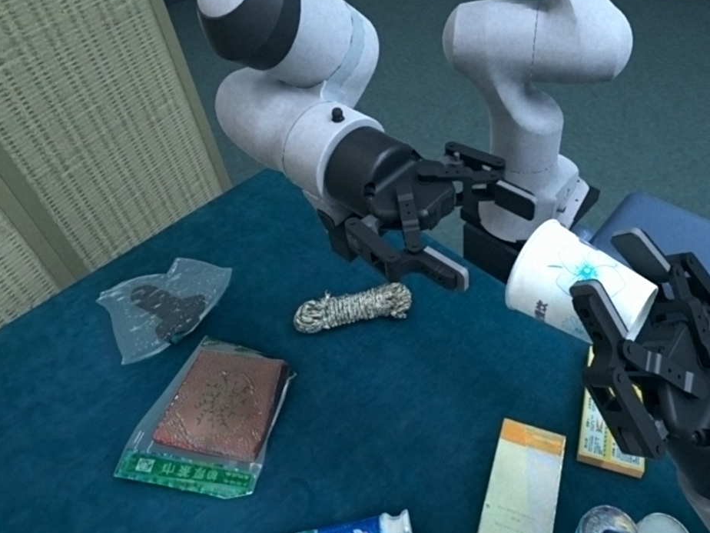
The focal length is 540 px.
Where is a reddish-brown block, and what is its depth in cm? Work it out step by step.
Location: (194, 414)
Edges: (180, 489), (234, 344)
Apparent span = sqrt((234 - 180)^2 + (489 - 344)^2) = 155 px
Physical span ≈ 19.6 cm
Depth = focal length * physical span / apparent span = 540 * 19.6 / 155 = 68.3 cm
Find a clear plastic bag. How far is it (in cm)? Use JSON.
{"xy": [189, 288], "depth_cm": 86.5}
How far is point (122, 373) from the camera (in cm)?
78.5
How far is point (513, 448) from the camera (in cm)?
61.4
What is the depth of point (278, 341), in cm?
81.5
